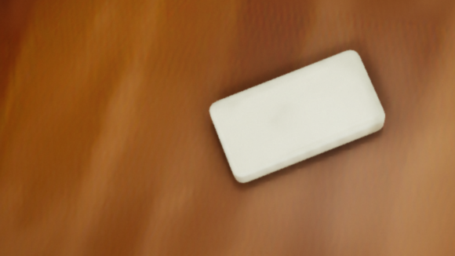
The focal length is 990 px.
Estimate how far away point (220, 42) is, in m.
0.32
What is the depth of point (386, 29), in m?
0.32
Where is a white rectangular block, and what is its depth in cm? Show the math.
Position in the image: (300, 114)
Edge pixels: (222, 145), (373, 86)
Apparent size = sqrt((373 - 222)^2 + (145 - 86)^2) = 162 px
True size ≈ 4.9 cm
Depth = focal length * true size / apparent size = 990 * 4.9 / 162 = 29.9 cm
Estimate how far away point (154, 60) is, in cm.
31.8
